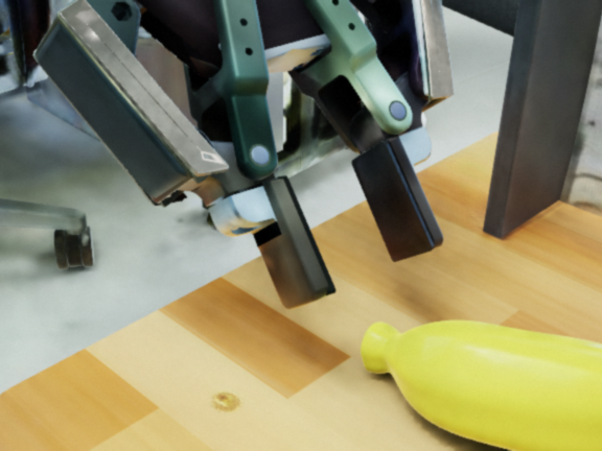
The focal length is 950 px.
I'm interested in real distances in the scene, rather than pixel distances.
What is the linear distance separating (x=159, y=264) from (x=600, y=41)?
3.571 feet

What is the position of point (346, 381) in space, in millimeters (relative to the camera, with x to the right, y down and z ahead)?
(14, 49, 299)

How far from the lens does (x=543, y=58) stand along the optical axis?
0.342 m

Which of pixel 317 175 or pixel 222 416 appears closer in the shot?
pixel 222 416

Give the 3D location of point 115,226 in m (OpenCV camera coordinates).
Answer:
(-0.292, 0.001, 1.491)

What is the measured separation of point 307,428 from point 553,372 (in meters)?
0.074

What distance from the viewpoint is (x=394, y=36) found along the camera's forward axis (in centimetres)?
32.0

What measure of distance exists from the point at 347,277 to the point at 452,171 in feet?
0.314

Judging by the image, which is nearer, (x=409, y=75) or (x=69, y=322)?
(x=409, y=75)

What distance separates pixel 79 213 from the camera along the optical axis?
1.327 metres

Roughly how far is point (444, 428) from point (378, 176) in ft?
0.271

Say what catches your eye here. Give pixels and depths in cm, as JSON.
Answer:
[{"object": "yellow banana", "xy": [558, 397], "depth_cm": 25.2}]

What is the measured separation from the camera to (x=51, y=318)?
50.45 inches

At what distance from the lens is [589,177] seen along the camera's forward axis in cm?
38.6

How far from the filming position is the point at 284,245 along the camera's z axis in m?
0.275

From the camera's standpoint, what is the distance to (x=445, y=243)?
36.9cm

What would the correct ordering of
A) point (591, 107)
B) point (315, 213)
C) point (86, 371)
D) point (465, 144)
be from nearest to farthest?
1. point (86, 371)
2. point (591, 107)
3. point (315, 213)
4. point (465, 144)

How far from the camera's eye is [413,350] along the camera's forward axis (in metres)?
0.271
